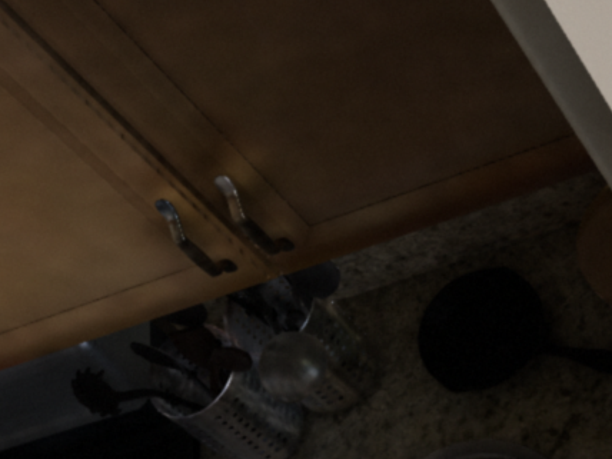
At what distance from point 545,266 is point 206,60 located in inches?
32.38

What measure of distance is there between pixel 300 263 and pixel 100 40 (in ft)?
1.124

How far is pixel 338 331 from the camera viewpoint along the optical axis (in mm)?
1807

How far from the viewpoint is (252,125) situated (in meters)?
1.203

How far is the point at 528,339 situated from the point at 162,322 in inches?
20.07

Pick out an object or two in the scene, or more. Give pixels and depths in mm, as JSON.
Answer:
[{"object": "spatula", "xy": [199, 349], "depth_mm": 1774}, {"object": "small black skillet", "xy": [475, 309], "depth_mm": 1865}]

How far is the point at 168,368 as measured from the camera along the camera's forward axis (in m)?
1.853

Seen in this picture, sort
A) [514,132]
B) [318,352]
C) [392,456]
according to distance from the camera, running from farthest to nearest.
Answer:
[392,456], [318,352], [514,132]

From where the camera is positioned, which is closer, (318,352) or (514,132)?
(514,132)

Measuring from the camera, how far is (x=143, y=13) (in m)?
1.088

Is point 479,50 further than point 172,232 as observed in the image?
No

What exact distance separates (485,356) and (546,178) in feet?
1.913

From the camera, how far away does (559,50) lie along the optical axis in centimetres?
68.5

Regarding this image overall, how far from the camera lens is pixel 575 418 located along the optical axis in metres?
1.739

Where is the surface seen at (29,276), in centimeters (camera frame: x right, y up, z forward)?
(-25.1, -4.3, 135.9)

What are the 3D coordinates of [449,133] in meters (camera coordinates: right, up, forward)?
(0.114, 0.077, 1.229)

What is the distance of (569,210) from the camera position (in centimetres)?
184.5

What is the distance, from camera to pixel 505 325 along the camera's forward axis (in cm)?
183.5
